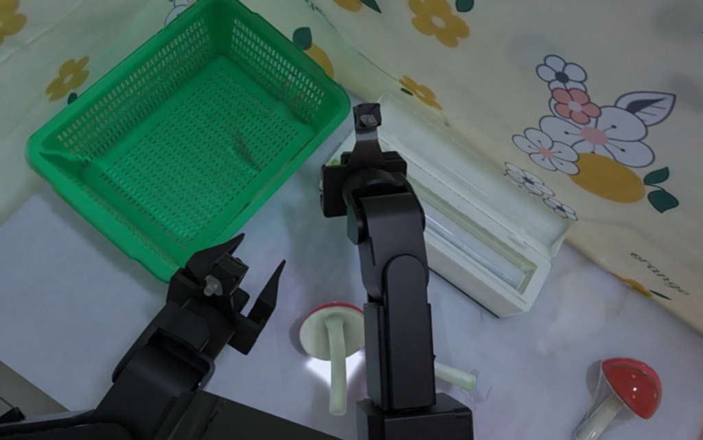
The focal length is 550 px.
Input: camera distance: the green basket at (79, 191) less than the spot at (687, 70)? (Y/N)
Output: N
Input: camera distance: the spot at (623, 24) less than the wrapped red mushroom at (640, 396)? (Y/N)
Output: Y
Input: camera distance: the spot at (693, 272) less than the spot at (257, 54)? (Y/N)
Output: Y
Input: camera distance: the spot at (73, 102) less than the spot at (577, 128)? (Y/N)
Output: N
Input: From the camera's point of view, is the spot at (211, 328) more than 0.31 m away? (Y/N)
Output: Y
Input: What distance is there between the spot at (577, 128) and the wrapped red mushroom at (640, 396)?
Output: 0.417 m
